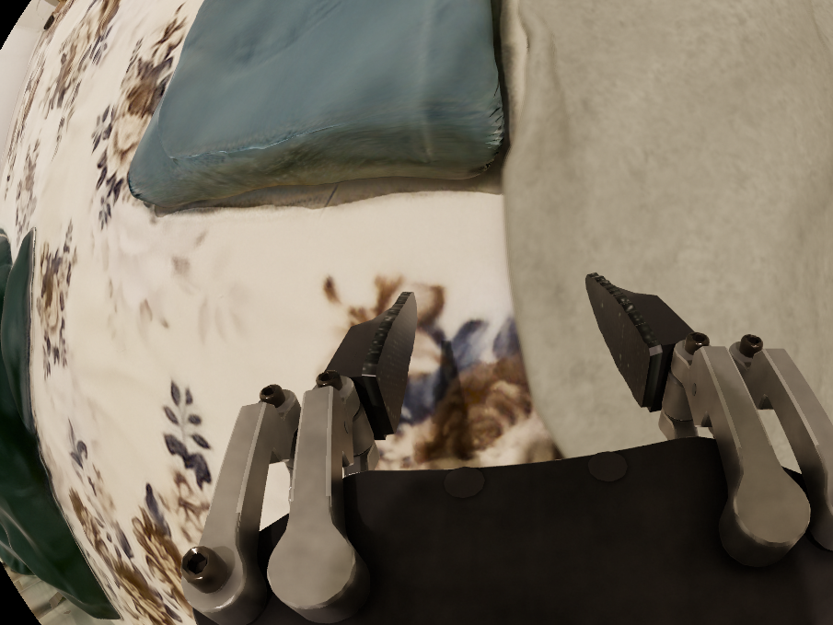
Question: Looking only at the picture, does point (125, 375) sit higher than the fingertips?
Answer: no

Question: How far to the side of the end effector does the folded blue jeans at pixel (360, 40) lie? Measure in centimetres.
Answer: left 5.6 centimetres

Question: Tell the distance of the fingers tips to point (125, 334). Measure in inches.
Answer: about 12.6 inches

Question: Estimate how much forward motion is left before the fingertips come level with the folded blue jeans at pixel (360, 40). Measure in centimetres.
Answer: about 2.6 centimetres

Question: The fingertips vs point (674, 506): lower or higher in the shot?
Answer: higher

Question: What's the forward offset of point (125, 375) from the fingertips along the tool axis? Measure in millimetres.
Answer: about 47 millimetres

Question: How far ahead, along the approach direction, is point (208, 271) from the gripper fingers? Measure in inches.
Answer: about 2.4 inches

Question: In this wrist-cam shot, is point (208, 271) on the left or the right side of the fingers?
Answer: left

